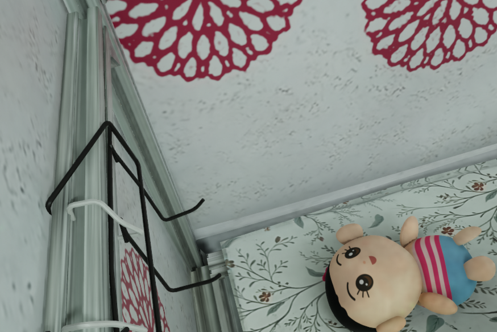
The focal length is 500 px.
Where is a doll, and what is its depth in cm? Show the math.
Position in the image: (375, 274)
Opposite edges: (325, 284), (494, 263)
Size in pixels = √((494 - 325)² + (284 - 263)²) = 170 px
True size ≈ 18.1 cm
Depth = focal length × true size / size in pixels = 500 × 18.1 / 170 = 53.2 cm
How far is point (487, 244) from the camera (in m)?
0.652
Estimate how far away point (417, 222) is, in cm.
61.9
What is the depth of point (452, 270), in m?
0.559
